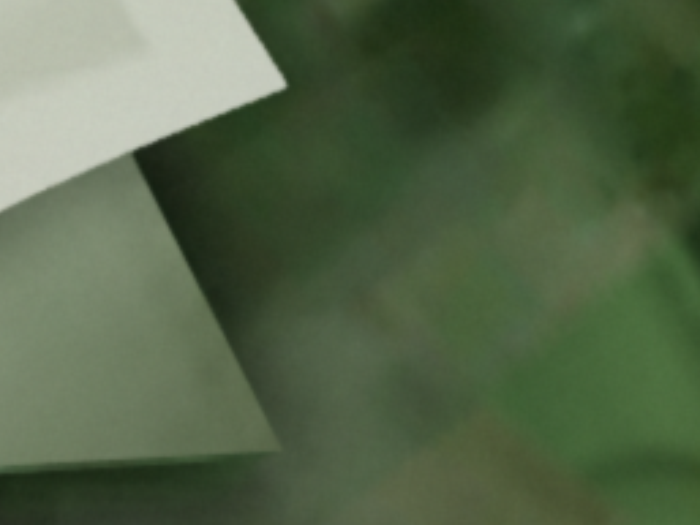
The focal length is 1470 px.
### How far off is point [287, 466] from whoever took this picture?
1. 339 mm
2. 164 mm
2.

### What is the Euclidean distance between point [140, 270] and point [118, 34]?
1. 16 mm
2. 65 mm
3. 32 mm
3.

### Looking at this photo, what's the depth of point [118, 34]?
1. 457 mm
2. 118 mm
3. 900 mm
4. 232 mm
2.

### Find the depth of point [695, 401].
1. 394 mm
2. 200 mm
2.

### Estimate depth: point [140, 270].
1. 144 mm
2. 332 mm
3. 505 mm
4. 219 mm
1.

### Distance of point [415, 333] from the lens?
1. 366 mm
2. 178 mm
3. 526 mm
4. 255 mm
2.

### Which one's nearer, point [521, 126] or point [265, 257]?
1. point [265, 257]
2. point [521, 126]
1.

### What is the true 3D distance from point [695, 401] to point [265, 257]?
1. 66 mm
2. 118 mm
1.

